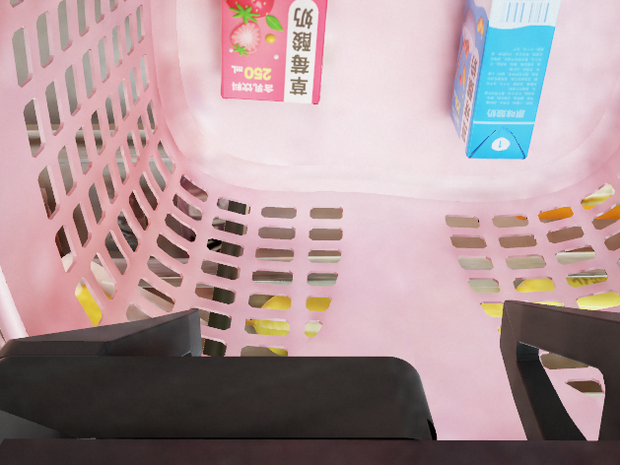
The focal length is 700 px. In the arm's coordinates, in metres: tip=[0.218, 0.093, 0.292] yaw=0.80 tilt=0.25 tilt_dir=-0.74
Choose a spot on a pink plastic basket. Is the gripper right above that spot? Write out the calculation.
Pink plastic basket: at (596, 61)
Spot straight below the gripper: (325, 21)
Offset right in the picture ≈ 0.186 m
Offset up in the picture ≈ -0.038 m
Picture right, in the arm's axes = (cos(yaw), sin(yaw)) = (cos(0.80), sin(0.80)) = (0.697, 0.717)
Picture up, in the arm's axes = (-sin(yaw), cos(yaw)) = (-0.717, 0.697)
Move = offset right × picture right + offset up × picture up = 0.186 × (0.697, 0.717) + (-0.038) × (-0.717, 0.697) = (0.157, 0.107) m
New position = tip + move = (0.218, 0.093) + (0.157, 0.107) = (0.375, 0.200) m
Distance to move = √(0.157² + 0.107²) = 0.190 m
Lined up (within 0.02 m)? 0.190 ≥ 0.02, so no
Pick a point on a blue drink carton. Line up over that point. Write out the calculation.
Blue drink carton: at (489, 57)
Spot straight below the gripper: (325, 21)
Offset right in the picture ≈ 0.095 m
Offset up in the picture ≈ -0.013 m
Picture right, in the arm's axes = (cos(yaw), sin(yaw)) = (cos(0.80), sin(0.80)) = (0.697, 0.717)
Picture up, in the arm's axes = (-sin(yaw), cos(yaw)) = (-0.717, 0.697)
Move = offset right × picture right + offset up × picture up = 0.095 × (0.697, 0.717) + (-0.013) × (-0.717, 0.697) = (0.076, 0.059) m
New position = tip + move = (0.218, 0.093) + (0.076, 0.059) = (0.294, 0.152) m
Distance to move = √(0.076² + 0.059²) = 0.096 m
Already lined up (within 0.02 m)? 0.096 ≥ 0.02, so no
